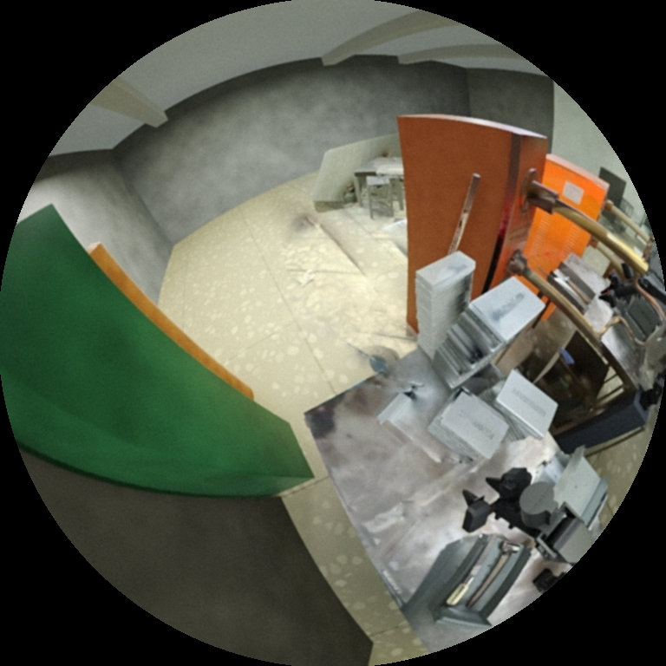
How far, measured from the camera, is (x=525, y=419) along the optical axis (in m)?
0.385

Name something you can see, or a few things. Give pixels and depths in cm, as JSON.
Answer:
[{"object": "grey vented panel", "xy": [505, 402], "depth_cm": 42.6}]

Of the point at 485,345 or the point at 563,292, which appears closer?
the point at 485,345

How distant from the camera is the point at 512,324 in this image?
349 millimetres

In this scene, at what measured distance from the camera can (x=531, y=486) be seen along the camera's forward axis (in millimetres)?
200

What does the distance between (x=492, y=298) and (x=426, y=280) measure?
17.1 centimetres

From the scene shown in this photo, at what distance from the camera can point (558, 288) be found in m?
0.679

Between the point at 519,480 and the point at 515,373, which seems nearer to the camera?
the point at 519,480

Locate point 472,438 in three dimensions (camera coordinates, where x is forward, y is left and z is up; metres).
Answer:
(0.455, -0.341, -0.258)

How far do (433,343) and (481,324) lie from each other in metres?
0.274

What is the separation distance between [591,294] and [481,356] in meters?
0.956

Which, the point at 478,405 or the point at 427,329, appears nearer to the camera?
the point at 478,405

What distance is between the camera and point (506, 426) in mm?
441

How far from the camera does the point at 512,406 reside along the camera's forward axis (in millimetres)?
415

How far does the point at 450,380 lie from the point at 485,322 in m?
0.262

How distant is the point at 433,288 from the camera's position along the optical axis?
0.512 meters

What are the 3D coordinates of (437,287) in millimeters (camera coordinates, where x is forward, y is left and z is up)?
(517, -255, 111)

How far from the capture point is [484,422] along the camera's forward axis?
467 millimetres
